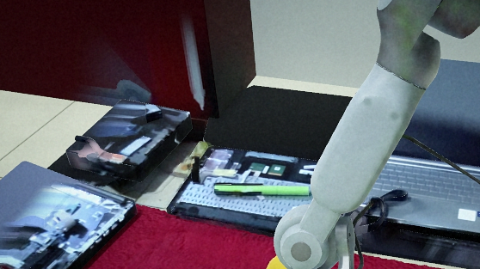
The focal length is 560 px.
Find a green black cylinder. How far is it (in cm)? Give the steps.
Pixel: (230, 188)
Endpoints: (214, 189), (308, 190)
Span in the image = sqrt((308 - 214)^2 + (190 - 189)^2) = 94 px
True span ≈ 19.4 cm
Depth = focal length * true span / span in the image = 560 * 19.4 / 94 = 115.6 cm
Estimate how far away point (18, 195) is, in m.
1.12
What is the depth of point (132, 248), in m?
1.05
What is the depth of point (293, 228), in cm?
71.4
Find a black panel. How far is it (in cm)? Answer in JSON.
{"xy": [281, 113], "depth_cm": 142.7}
